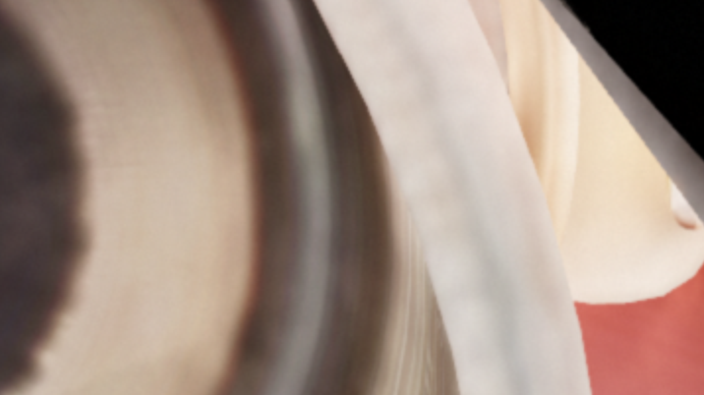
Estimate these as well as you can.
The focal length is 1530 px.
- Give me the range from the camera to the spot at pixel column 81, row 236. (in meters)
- The depth is 0.252 m.
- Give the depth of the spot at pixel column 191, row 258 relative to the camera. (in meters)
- 0.252 m.
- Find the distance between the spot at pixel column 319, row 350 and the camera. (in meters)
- It's about 0.245 m away.
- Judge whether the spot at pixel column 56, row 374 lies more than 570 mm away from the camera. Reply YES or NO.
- NO
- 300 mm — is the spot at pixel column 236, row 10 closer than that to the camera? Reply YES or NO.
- YES
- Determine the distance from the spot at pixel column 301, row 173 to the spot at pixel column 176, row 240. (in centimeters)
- About 2.6 cm.
